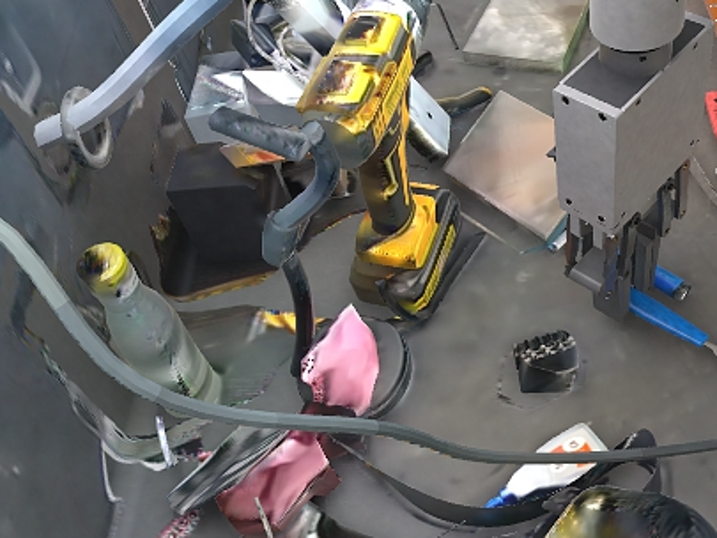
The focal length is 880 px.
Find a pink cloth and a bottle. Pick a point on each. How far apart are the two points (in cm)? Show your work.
Pink cloth: pixel (328, 370), depth: about 61.0 cm
Bottle: pixel (151, 315), depth: about 56.3 cm
Difference across the image: about 11.6 cm
Depth difference = 61.0 - 56.3 = 4.7 cm
Distance = sqrt(difference across the image^2 + depth difference^2) = sqrt(11.6^2 + 4.7^2) = 12.5 cm
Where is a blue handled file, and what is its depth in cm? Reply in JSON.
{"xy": [645, 301], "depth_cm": 62.3}
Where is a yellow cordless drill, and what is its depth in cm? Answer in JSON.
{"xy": [402, 253], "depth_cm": 65.4}
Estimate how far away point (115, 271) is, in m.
0.523
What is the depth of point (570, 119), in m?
0.467
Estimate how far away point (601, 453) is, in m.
0.438
